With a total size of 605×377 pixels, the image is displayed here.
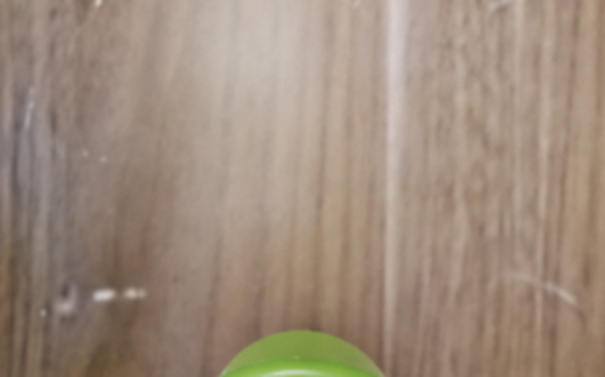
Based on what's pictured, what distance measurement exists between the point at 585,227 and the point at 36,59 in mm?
142

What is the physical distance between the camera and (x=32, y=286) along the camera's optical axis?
0.141 m

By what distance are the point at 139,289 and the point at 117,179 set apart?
28 millimetres

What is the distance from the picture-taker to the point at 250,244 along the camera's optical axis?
0.141 metres

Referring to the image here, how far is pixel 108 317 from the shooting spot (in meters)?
0.142

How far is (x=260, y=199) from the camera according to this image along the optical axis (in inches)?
5.54

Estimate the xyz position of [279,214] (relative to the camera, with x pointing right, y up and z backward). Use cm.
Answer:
(-0.6, -0.6, -14.1)

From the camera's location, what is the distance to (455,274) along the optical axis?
142 mm

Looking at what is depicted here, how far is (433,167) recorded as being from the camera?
0.141 metres

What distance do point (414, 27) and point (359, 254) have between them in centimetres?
5.8

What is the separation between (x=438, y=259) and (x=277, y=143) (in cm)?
4.9

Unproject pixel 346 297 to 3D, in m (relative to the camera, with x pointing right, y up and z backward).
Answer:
(0.011, -0.026, -0.142)

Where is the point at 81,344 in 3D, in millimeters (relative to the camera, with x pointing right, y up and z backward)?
(-55, -38, -142)

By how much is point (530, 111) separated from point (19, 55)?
5.04 inches

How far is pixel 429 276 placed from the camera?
14.2 cm

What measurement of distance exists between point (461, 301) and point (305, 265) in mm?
39

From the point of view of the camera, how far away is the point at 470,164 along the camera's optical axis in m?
0.141

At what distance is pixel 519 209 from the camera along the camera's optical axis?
0.465ft
